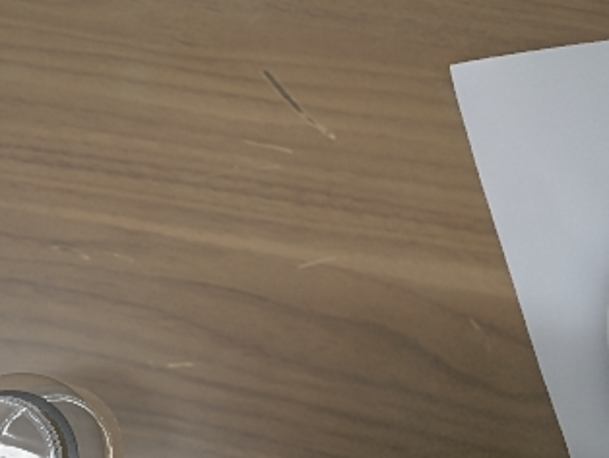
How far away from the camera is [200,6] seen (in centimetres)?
29.1

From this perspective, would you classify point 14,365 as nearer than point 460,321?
Yes

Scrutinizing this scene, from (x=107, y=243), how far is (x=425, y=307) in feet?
0.379

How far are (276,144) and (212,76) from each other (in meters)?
0.037

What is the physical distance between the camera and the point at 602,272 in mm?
280

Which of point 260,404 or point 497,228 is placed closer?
point 260,404

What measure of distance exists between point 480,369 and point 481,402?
0.011 metres

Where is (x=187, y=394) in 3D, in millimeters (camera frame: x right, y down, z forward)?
(-40, 56, 253)

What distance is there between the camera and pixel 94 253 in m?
0.261

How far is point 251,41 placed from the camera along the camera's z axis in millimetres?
289

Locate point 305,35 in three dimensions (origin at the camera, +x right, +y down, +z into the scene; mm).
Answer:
(0, -76, 293)

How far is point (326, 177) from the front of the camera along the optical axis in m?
0.279

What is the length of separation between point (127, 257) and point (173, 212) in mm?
23

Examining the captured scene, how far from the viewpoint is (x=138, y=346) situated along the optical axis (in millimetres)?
255

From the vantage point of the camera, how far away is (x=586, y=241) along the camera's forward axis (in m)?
0.283

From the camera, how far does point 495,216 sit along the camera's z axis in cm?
28.1

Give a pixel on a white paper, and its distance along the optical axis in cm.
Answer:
(573,142), 29.2 cm
